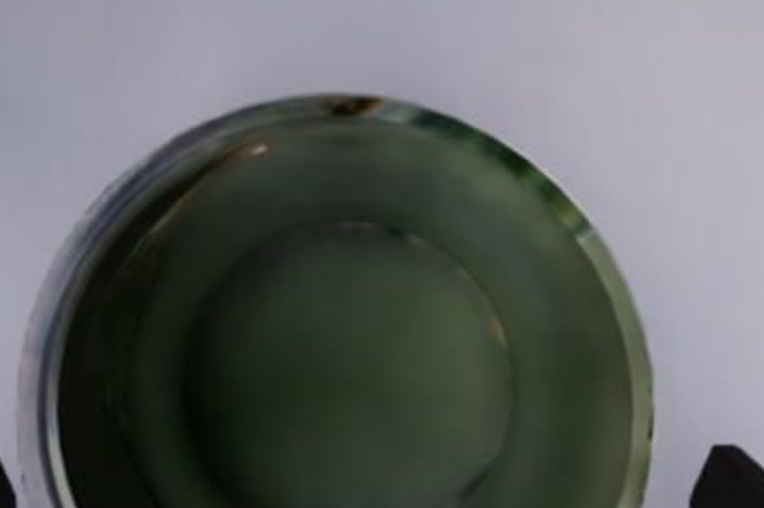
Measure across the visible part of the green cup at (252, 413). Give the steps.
Actual size: about 7.5 cm
Opposite edges: (13, 413), (655, 413)
Size in pixels = 655 - 13 = 642 px
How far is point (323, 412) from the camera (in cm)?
18.0
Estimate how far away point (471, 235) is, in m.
0.147
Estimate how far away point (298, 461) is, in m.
0.179
